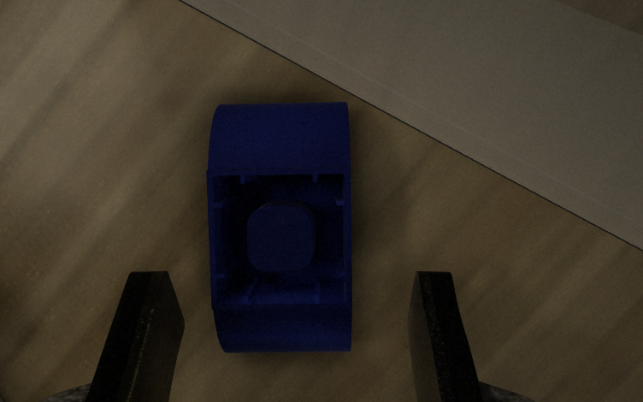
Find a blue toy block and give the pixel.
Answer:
(263, 147)

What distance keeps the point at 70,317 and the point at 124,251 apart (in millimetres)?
25

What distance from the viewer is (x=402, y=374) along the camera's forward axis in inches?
5.20

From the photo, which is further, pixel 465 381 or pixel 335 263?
pixel 335 263

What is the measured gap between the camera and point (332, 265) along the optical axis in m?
0.123

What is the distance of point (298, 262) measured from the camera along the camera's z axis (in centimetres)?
10.5

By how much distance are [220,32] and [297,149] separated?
44 mm

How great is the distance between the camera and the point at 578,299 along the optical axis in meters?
0.130

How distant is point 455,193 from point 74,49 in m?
0.109

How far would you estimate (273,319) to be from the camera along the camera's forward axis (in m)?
0.109

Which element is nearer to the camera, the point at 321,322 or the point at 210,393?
the point at 321,322

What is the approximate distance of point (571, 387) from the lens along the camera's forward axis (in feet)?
0.432

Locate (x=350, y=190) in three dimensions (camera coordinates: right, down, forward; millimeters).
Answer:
(6, -2, 103)

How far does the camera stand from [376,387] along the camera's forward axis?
133 mm

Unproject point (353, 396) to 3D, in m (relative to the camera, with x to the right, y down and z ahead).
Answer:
(0.009, 0.055, 0.133)

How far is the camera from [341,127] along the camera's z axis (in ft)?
0.353

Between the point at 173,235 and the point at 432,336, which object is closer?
the point at 432,336

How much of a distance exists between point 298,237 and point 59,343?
3.19 inches
